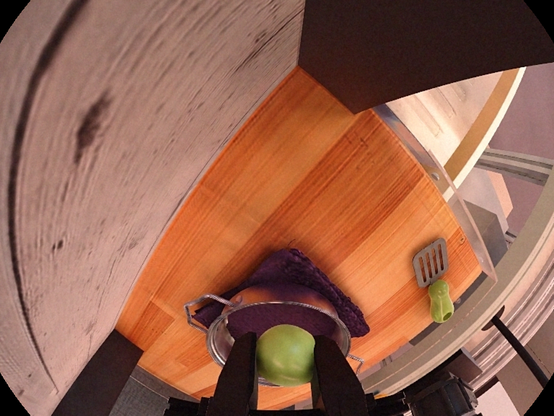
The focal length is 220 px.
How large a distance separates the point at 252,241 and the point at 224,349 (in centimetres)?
9.0

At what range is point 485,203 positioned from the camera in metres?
0.442

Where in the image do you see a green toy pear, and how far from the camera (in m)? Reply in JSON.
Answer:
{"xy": [286, 347], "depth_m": 0.082}

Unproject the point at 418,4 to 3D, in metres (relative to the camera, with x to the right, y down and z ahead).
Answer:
(0.027, -0.039, 0.023)

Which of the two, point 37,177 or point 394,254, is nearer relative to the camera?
point 37,177

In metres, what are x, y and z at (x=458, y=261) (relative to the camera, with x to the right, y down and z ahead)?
(0.157, 0.046, 0.143)

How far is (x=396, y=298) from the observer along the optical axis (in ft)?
0.507

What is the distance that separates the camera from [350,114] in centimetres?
11.8

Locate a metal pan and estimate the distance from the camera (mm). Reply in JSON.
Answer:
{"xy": [278, 289], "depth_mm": 129}

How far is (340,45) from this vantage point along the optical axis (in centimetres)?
6.0

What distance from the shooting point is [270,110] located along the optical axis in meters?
0.120

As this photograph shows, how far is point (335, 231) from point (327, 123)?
68 mm

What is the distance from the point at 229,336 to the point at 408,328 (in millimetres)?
165

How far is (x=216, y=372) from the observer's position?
196mm

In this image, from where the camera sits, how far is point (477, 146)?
18.4cm

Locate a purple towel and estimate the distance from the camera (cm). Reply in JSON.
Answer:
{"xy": [296, 267], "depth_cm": 13.4}

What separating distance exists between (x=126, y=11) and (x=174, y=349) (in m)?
0.264

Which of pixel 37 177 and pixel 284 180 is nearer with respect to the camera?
pixel 37 177

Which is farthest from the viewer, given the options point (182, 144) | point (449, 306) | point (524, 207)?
point (524, 207)

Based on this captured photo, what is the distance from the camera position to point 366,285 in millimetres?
151
